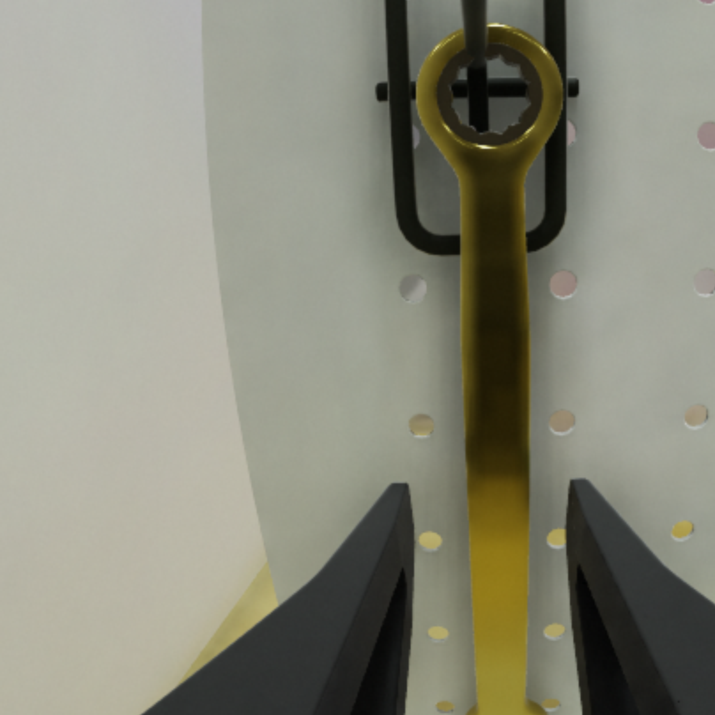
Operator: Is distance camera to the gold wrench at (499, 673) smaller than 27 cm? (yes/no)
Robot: yes
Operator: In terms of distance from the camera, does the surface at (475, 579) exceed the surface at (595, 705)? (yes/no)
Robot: yes
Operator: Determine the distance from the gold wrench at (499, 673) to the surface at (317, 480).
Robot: 5.9 cm
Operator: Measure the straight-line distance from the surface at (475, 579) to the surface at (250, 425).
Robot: 5.3 cm
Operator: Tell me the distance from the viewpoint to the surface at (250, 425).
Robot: 12.5 cm
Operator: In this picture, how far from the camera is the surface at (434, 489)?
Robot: 12.2 cm
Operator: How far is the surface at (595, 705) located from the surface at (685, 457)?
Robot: 5.2 cm
